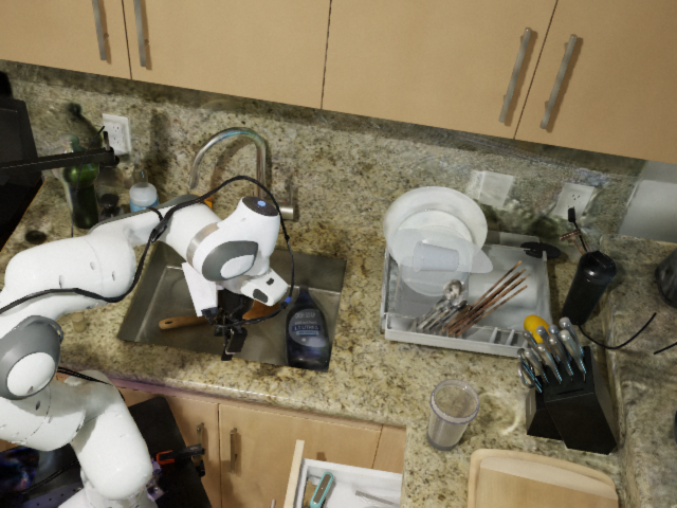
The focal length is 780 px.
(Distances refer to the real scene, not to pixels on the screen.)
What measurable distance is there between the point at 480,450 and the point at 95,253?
3.234 ft

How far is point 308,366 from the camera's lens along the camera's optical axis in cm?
200.4

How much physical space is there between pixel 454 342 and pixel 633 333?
0.433 metres

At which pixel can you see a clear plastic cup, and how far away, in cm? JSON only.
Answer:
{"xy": [452, 400], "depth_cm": 171.6}

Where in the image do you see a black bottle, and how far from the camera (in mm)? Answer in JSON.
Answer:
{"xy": [604, 268], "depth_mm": 1863}

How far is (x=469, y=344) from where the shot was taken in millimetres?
1844

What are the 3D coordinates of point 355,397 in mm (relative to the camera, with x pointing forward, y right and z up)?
(1805, 41, -333)

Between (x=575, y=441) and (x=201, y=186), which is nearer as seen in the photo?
(x=575, y=441)

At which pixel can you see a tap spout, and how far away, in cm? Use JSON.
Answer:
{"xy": [261, 178], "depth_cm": 204.5}

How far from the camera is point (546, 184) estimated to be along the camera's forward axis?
79.33 inches

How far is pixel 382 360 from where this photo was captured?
6.188 feet

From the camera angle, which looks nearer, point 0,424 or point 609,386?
point 0,424

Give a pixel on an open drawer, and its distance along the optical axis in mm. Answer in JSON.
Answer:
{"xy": [372, 484], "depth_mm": 1776}

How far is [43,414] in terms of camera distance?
46.20 inches

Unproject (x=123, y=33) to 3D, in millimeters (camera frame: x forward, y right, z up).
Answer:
(1516, -419, 430)

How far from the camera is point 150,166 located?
2153mm

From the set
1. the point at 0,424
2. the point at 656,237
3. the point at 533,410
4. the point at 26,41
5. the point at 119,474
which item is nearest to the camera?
the point at 0,424

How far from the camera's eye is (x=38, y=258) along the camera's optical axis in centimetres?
109.0

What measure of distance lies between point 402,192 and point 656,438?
2.860ft

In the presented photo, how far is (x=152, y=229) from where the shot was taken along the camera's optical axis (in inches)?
52.63

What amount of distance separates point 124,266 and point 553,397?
957mm

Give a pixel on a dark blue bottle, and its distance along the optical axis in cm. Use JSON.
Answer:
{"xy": [303, 316], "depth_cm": 208.1}
